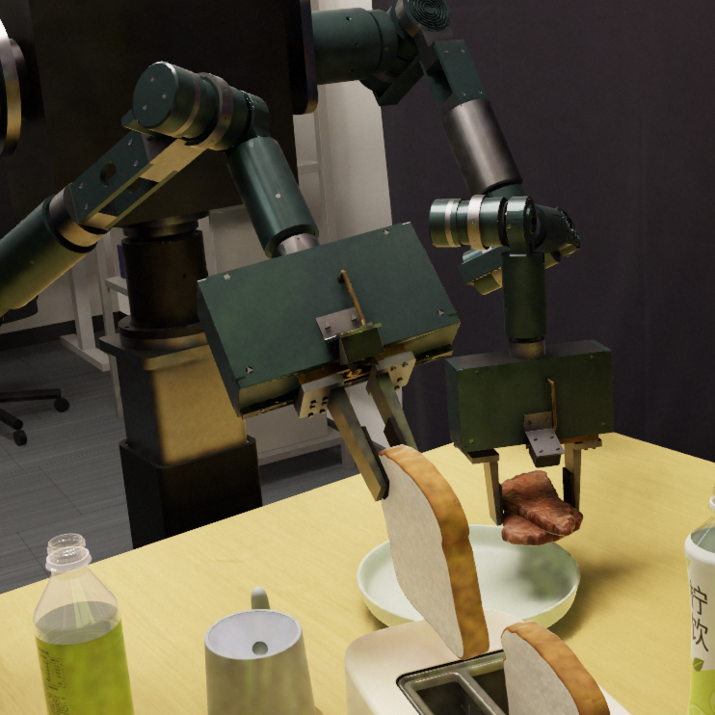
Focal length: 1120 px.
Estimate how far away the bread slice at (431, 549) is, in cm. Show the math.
Actual size ≈ 12.1 cm
Opposite edges: (411, 447), (452, 652)
Size in the image = √((452 - 411)² + (652 - 447)²) = 209 px
Depth = focal length × actual size / size in the image = 1120 × 12.1 / 209 = 64.8 cm
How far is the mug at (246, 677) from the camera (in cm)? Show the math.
Actual size ≈ 8.1 cm
Opposite edges: (206, 684), (308, 667)
Size in the image = √((308 - 206)² + (684 - 667)²) = 103 px
Depth = focal length × actual size / size in the image = 1120 × 8.1 / 103 = 88.1 cm
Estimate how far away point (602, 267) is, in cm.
203.2
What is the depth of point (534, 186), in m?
2.154
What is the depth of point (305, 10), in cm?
134.7
